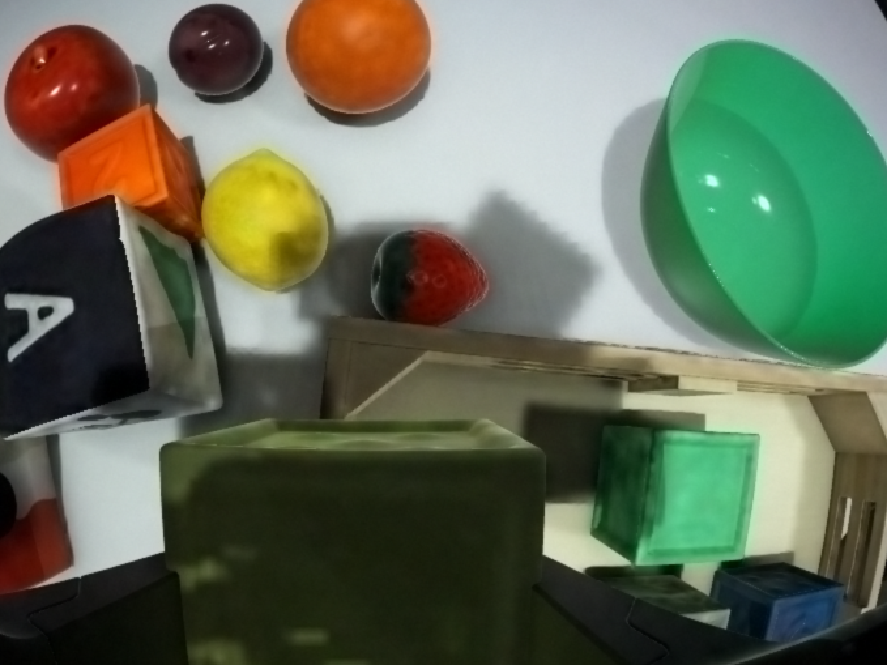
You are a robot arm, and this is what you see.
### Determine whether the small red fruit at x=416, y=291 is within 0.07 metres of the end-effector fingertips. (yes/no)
No.

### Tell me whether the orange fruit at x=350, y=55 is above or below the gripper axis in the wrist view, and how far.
Up: 0.156 metres.

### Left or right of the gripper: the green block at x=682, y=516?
Right.

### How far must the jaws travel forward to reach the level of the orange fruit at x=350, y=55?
0.111 metres.

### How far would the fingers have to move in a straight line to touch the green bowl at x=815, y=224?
0.291 metres.

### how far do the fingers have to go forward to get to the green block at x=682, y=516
0.080 metres.

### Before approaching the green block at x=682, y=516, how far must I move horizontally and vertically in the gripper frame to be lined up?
Right: 0.116 metres, down: 0.032 metres.

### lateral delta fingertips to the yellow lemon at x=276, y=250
Left: 0.044 metres.

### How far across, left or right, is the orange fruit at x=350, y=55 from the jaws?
Left: 0.015 metres.

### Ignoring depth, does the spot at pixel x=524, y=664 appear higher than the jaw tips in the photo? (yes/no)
No.

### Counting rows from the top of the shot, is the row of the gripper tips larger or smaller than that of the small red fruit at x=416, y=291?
Larger.

